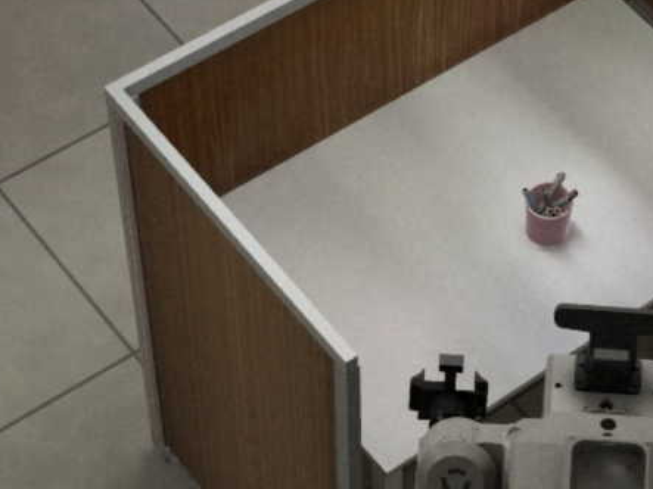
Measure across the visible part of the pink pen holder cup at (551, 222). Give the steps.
Real span ≈ 8.5 cm
Edges: (524, 222), (568, 223)
Span in the image = √((568 - 524)² + (223 - 222)²) = 44 px
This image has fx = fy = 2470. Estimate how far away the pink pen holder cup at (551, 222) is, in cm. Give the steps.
Depth = focal length · real span / span in the image = 2470 · 8.5 / 44 = 477.2 cm
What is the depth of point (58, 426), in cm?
541.7
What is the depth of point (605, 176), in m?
4.929
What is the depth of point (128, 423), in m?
5.425
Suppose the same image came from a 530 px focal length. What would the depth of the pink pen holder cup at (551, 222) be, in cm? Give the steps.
Depth = focal length · real span / span in the image = 530 · 8.5 / 44 = 102.4 cm
